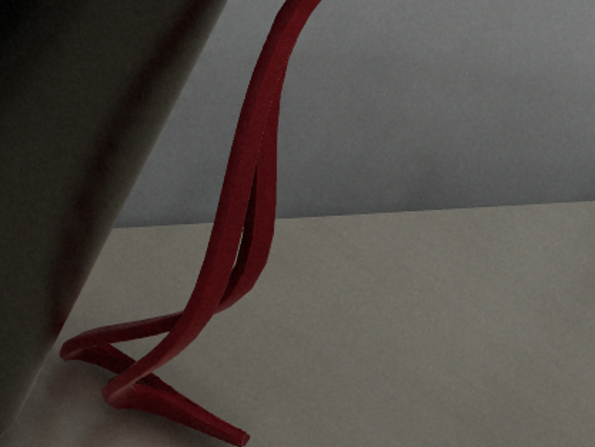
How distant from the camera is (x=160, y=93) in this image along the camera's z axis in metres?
0.277

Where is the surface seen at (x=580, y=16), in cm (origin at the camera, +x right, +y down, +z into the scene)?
(11.8, -8.6, 63.6)

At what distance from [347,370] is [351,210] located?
152mm

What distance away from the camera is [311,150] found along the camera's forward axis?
52.4 cm

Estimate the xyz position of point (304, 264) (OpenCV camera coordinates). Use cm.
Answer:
(0.2, 1.4, 49.2)

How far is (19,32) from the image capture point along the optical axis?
0.827 ft

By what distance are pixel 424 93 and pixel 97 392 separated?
25.1cm

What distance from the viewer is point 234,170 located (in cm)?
27.6

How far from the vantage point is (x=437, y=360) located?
472 millimetres

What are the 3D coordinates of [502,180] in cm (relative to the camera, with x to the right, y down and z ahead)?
(9.2, -1.9, 67.8)

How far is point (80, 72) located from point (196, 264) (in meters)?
0.192

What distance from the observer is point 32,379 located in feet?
1.000

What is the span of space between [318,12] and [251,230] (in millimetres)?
202

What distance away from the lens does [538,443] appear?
0.451 m

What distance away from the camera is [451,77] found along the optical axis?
0.576 meters

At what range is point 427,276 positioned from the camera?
1.777 ft
